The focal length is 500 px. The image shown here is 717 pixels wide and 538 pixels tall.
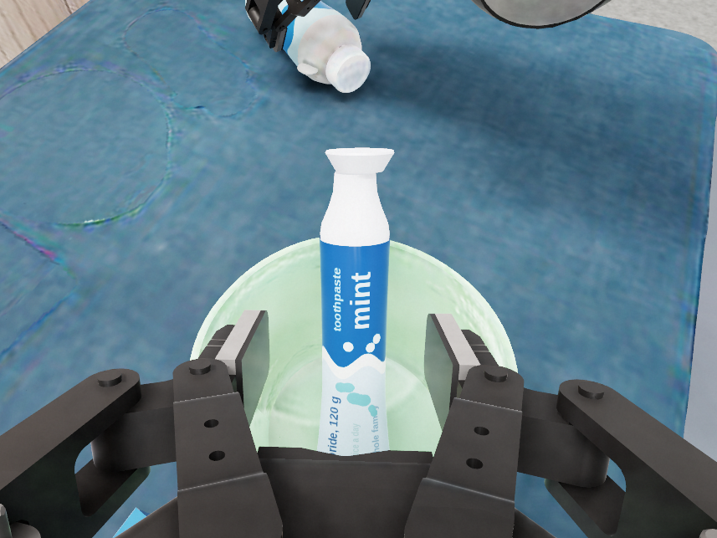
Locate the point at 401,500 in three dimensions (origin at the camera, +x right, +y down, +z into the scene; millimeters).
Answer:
(6, 35, 76)

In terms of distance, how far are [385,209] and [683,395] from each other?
0.247m

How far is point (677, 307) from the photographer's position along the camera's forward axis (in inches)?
14.80

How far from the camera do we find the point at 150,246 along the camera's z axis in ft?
1.307

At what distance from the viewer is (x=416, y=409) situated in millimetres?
326

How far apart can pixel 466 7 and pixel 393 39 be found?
0.354 ft

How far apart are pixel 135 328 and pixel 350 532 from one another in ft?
1.085

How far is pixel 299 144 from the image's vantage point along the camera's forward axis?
0.467 m

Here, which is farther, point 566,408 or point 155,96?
point 155,96

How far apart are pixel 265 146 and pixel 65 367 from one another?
254 mm

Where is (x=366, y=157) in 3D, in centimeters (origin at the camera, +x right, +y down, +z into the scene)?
(0.3, -4.8, 21.6)

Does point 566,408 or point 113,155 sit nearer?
point 566,408

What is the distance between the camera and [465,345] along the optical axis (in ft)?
0.428

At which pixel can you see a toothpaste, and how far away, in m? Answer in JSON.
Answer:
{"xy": [362, 311], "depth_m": 0.238}

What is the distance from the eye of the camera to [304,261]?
26.7 cm

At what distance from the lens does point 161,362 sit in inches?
13.47

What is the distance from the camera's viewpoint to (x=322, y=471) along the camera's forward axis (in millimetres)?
81
